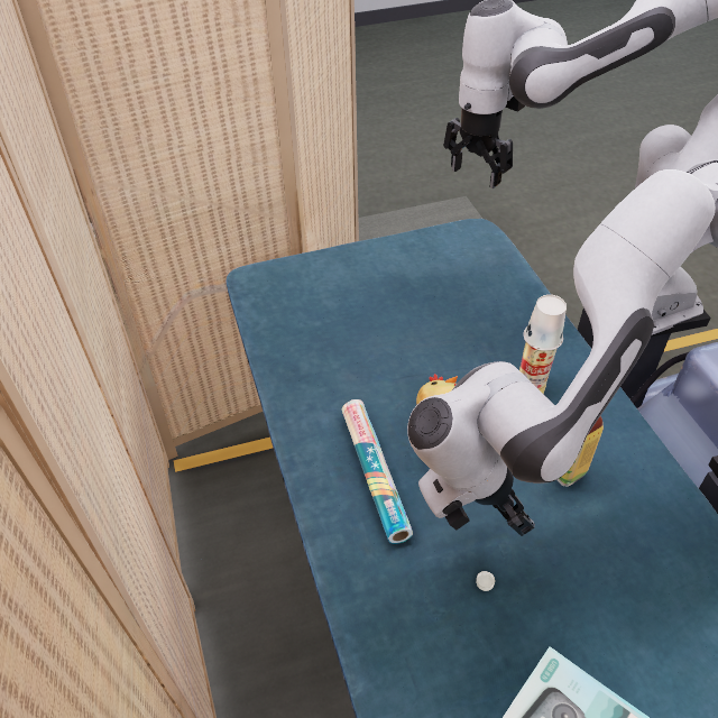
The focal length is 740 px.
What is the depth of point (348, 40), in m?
2.027
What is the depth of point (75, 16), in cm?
138.5
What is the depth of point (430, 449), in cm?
94.2
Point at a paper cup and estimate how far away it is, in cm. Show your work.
Location: (536, 334)
Edges: (542, 349), (547, 295)
Size in the image = √((547 - 542)² + (349 - 295)²) = 54 px
Actual size ≈ 10.1 cm
Depth = focal length · actual size / size in the image = 740 · 10.1 / 54 = 138.4 cm
